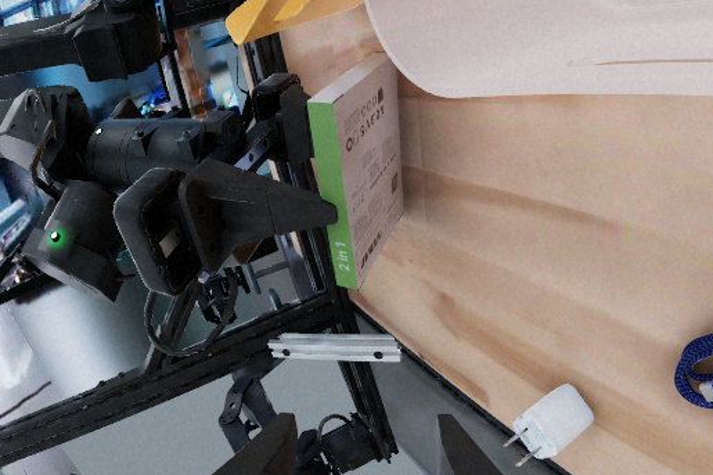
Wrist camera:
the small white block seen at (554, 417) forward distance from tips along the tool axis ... 6.5 centimeters
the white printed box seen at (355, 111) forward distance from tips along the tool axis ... 13.7 centimeters
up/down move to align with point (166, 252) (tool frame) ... 1.0 centimeters down
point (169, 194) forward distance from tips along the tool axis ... 11.7 centimeters
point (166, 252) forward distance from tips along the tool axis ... 10.4 centimeters
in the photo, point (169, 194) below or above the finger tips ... above
